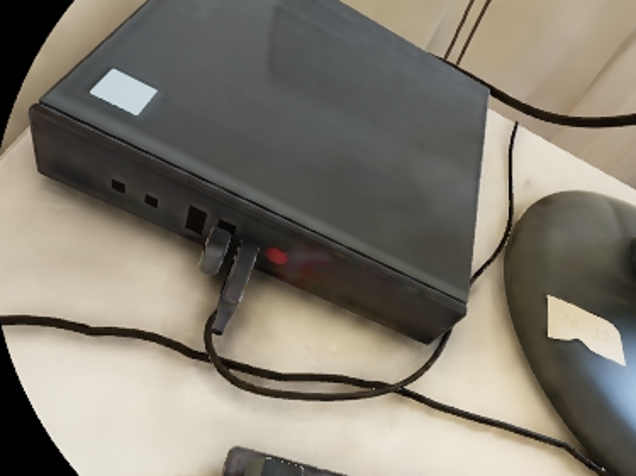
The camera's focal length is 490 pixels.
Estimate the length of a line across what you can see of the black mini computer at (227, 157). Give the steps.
True span: about 20.1 cm
Edges: (34, 148), (481, 170)
Span in the image = sqrt((481 - 34)^2 + (170 - 148)^2) = 448 px
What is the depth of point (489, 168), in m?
0.332
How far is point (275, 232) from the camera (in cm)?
19.0
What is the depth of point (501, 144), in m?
0.353
